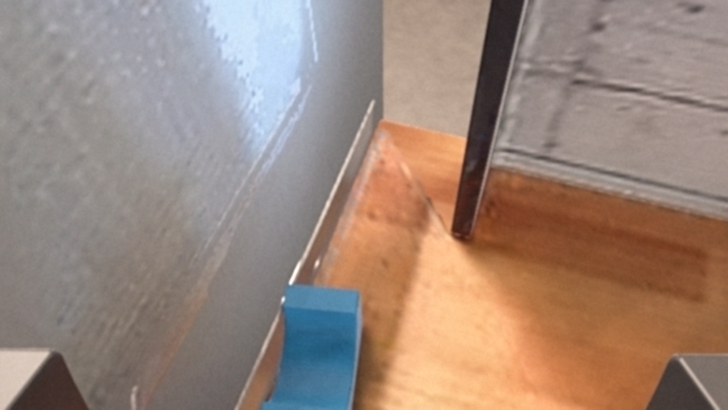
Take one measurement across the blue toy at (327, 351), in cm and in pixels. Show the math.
Real size ≈ 3.1 cm
Edge pixels: (283, 346), (358, 356)
Size in pixels = √((358 - 283)² + (356 - 346)²) = 76 px
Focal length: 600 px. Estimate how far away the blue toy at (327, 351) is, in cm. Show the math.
Distance from the camera = focal length × real size / size in pixels = 600 × 3.1 / 76 = 24.5 cm
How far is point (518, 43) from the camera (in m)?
0.246
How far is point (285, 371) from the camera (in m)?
0.243
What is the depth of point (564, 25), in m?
0.232
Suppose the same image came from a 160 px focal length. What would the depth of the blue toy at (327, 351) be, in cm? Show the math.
Distance from the camera = focal length × real size / size in pixels = 160 × 3.1 / 76 = 6.5 cm
